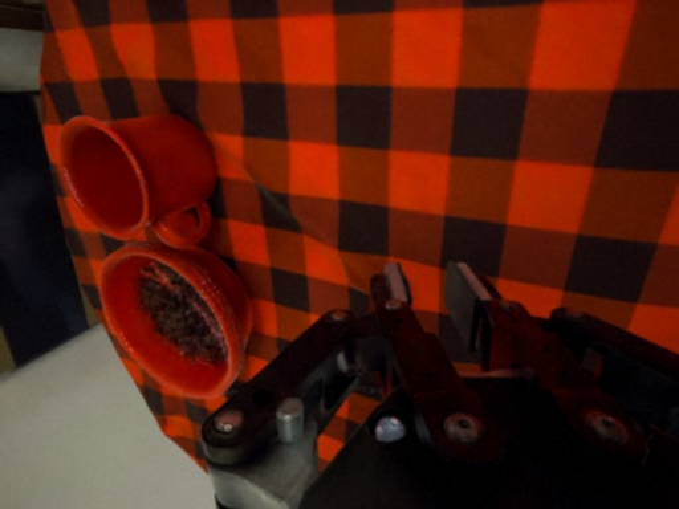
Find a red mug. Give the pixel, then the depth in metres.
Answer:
(114, 159), 0.324 metres

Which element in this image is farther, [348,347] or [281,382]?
[348,347]

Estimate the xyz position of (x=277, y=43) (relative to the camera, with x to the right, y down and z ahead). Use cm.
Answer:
(-4.3, -14.8, 26.2)

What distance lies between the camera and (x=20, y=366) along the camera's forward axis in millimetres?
815

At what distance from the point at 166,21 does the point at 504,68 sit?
0.834ft

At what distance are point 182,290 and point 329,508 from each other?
1.106ft

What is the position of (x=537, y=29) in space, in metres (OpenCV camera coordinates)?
(0.106, -0.120, 0.200)

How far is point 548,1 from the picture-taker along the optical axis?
0.194m

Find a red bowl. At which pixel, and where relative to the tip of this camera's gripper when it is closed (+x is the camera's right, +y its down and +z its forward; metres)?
(130, 260), offset (-0.235, -0.007, 0.186)

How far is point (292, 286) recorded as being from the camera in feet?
1.146

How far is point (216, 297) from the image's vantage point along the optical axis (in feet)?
1.005

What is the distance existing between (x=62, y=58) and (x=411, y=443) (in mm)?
452

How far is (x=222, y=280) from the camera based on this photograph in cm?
33.0

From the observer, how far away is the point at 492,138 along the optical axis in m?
0.230

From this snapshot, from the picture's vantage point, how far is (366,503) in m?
0.065

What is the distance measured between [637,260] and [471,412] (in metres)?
0.218

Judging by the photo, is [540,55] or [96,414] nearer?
[540,55]

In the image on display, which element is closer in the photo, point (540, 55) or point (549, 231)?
point (540, 55)

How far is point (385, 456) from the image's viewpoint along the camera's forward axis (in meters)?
0.073
